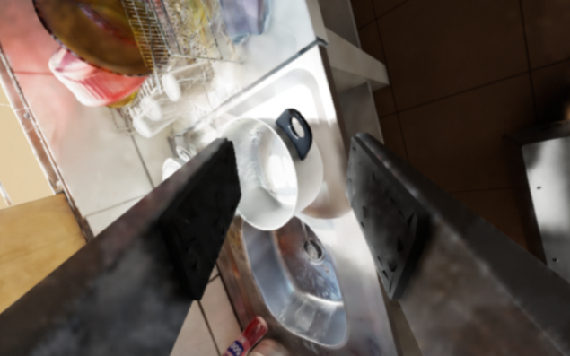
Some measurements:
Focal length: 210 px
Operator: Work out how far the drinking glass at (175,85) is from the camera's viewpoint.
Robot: 14.9 in
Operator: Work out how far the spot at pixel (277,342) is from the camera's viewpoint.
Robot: 28.3 in
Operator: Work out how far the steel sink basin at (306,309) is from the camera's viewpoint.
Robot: 29.1 in
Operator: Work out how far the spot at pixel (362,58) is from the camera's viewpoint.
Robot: 28.4 in
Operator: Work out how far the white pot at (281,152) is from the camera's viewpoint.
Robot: 19.1 in
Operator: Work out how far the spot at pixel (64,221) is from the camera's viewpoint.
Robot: 21.0 in
